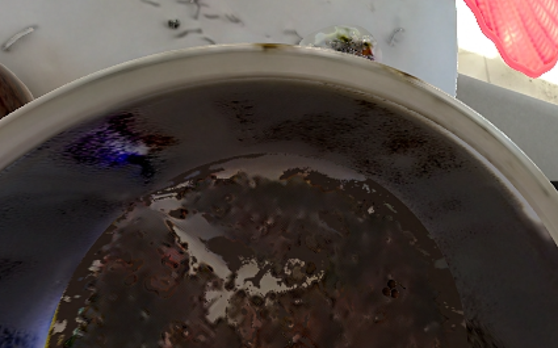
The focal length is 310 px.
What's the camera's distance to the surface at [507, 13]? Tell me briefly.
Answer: About 199 mm.
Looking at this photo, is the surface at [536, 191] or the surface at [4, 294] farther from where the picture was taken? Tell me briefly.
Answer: The surface at [4, 294].
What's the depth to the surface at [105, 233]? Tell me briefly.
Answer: Approximately 156 mm.
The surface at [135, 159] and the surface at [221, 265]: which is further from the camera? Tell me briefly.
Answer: The more distant is the surface at [221, 265].
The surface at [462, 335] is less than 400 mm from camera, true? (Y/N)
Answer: Y.
